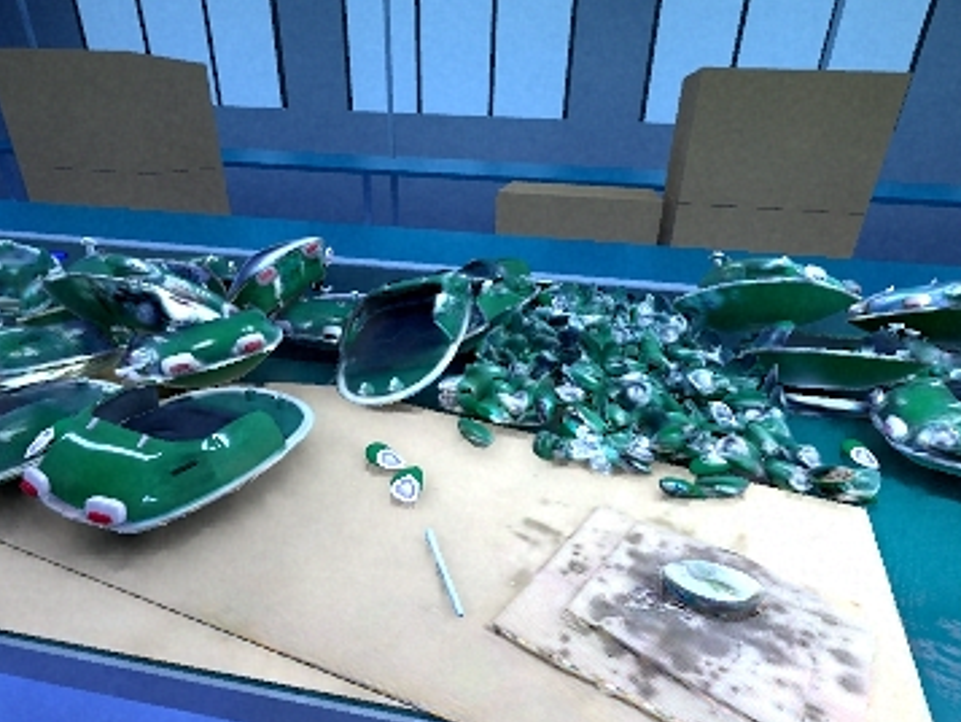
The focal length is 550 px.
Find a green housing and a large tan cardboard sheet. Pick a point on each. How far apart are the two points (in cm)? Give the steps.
Green housing: at (138, 480), depth ≈ 32.0 cm
Large tan cardboard sheet: at (351, 572), depth ≈ 32.6 cm
Difference in the image plane ≈ 13.4 cm
Depth difference = 32.6 - 32.0 = 0.6 cm
Distance = √(difference in the image plane² + depth difference²) = √(13.4² + 0.6²) = 13.4 cm
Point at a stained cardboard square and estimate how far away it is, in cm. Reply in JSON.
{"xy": [830, 677], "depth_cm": 27.1}
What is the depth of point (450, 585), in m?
0.314
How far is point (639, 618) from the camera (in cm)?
29.6
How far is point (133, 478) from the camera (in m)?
0.321
